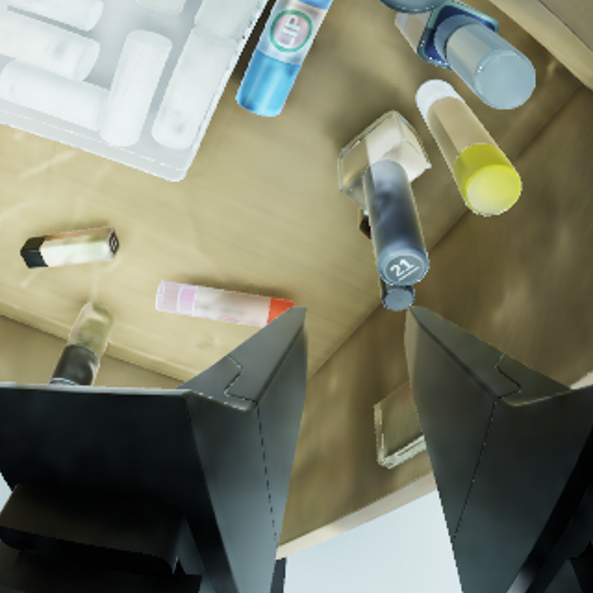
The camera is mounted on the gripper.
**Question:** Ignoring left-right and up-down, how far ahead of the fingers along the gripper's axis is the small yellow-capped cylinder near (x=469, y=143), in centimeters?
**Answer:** The small yellow-capped cylinder near (x=469, y=143) is 2.5cm ahead.

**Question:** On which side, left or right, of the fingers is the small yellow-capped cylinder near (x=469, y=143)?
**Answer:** The answer is right.

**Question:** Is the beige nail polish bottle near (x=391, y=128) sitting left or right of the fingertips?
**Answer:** Pretty sure it's right.

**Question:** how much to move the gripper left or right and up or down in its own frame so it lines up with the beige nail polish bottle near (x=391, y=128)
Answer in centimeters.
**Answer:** It's 1.6cm right and 4.5cm up.

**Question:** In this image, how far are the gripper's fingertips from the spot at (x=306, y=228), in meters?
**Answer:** Around 0.107m to the spot at (x=306, y=228).

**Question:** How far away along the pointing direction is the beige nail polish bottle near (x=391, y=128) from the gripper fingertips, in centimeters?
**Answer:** I'd say 7.1cm.

